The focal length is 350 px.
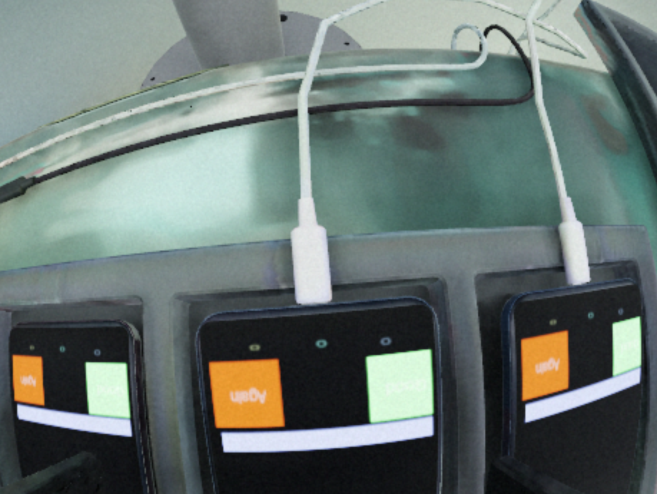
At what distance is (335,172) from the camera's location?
0.465ft

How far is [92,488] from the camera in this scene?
53 mm

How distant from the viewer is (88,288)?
105mm

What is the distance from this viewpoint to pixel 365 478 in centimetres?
8.9

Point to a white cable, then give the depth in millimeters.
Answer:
(553, 153), 116 millimeters

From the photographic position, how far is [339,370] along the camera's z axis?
96 millimetres

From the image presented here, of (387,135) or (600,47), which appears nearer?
(387,135)

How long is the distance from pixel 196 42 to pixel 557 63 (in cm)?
49.4

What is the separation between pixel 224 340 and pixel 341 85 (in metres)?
0.12

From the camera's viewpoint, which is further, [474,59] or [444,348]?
[474,59]

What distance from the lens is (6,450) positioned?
9.0 cm

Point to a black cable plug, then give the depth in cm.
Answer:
(3, 191), 13.3 cm

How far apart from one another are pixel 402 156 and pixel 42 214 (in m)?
0.18

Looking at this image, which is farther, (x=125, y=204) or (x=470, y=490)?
(x=125, y=204)

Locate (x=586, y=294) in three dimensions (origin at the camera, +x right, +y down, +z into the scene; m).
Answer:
(0.094, 0.015, 0.102)

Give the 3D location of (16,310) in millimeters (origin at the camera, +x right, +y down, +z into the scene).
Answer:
(-145, 26, 115)

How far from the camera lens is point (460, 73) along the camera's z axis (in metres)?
0.16

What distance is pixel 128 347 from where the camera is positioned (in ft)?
0.35
